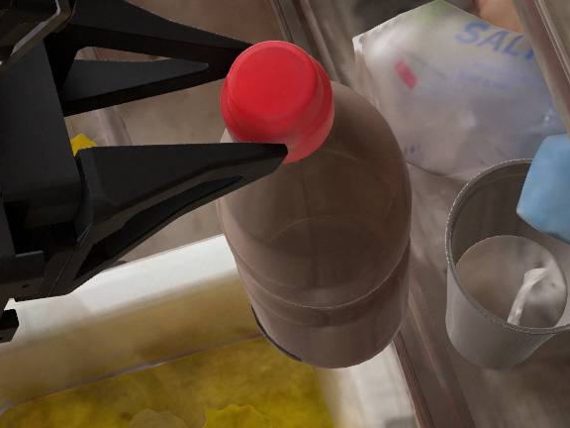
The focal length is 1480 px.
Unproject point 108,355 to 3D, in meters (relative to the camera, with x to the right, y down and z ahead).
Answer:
(-0.096, 0.077, 0.804)

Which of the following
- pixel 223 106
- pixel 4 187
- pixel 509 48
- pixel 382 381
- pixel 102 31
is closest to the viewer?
pixel 4 187

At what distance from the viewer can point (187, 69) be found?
0.46 meters

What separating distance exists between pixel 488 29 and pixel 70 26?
1.527 ft

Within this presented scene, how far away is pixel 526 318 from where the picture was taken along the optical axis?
2.726 feet

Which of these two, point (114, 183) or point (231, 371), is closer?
point (114, 183)

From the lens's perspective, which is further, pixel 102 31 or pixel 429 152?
pixel 429 152

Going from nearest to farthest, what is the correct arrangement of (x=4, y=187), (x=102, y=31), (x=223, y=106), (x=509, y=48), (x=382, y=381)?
(x=4, y=187)
(x=102, y=31)
(x=223, y=106)
(x=382, y=381)
(x=509, y=48)

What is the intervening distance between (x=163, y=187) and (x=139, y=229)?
4.0 centimetres

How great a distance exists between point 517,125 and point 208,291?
0.19 meters

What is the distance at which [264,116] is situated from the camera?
0.44 m

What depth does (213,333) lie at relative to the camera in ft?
2.71

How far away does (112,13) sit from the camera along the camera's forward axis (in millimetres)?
422

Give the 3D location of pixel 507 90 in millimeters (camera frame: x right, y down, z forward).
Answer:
(118, -66, 790)

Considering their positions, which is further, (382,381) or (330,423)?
(330,423)

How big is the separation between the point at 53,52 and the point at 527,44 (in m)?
0.44

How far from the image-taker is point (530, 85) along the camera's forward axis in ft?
2.59

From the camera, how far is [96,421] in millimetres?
826

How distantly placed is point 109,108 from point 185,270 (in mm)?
274

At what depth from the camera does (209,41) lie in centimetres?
44.4

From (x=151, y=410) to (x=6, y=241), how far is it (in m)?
0.47

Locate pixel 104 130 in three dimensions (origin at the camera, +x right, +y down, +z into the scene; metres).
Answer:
(-0.123, -0.057, 1.005)

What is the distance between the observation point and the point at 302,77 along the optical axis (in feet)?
1.44
